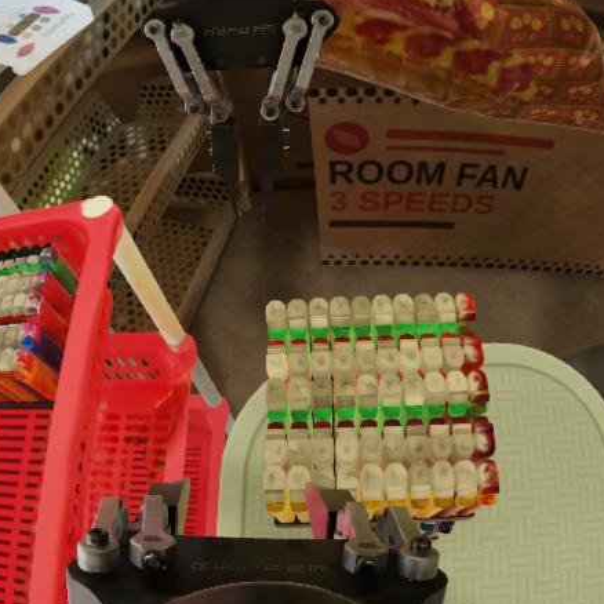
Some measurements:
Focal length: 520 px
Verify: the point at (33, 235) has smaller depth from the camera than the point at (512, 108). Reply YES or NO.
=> YES.
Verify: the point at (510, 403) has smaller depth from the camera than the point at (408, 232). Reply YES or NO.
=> YES.
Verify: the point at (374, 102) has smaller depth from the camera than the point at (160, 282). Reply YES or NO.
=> YES.
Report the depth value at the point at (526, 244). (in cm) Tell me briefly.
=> It's roughly 101.8 centimeters from the lens.
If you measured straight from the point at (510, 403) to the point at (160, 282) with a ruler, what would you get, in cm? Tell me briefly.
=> Approximately 86.9 centimeters.
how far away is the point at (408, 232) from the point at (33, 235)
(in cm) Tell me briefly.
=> I get 75.7 centimeters.
